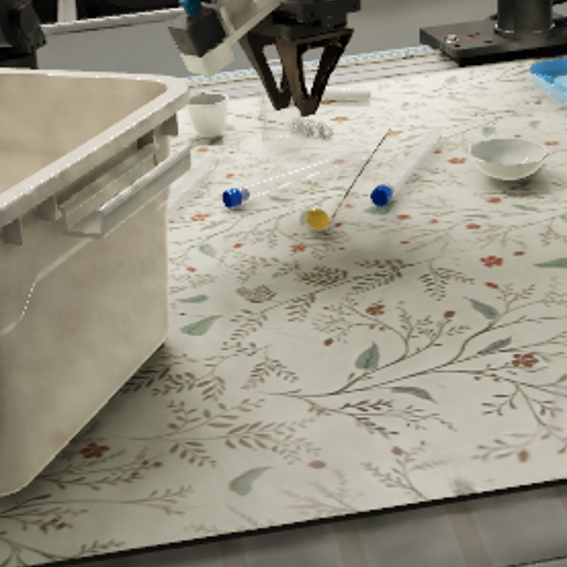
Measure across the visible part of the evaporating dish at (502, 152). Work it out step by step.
Actual size ≈ 6.1 cm
Opposite edges: (470, 158), (546, 158)
Apparent size = 546 - 470 = 76 px
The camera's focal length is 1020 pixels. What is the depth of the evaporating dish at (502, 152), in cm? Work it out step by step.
Distance = focal length * actual size / apparent size = 1020 * 6.1 / 76 = 81.9 cm
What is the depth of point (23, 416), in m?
0.53
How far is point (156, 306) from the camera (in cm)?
64.4
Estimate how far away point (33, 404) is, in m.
0.53
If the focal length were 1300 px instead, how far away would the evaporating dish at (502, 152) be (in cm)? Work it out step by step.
Distance = focal length * actual size / apparent size = 1300 * 6.1 / 76 = 104.3 cm
